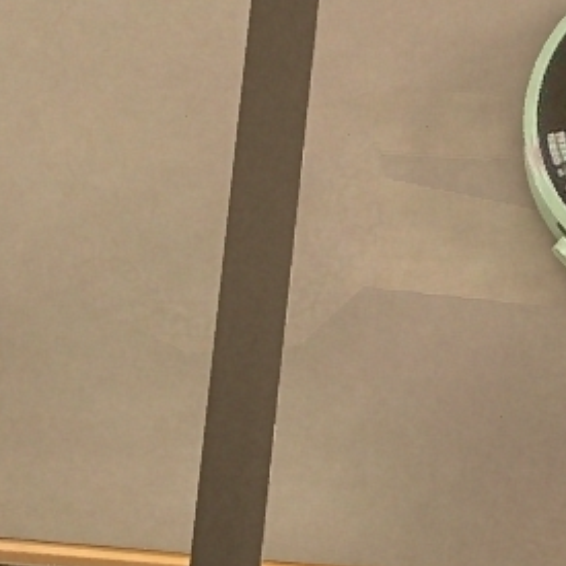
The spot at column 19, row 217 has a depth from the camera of 3.42 m.
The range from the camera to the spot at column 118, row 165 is 3.42 m.
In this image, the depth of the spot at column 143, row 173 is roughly 3.42 m.
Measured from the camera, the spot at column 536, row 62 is 3.34 m away.
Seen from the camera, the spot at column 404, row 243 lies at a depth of 3.38 m.
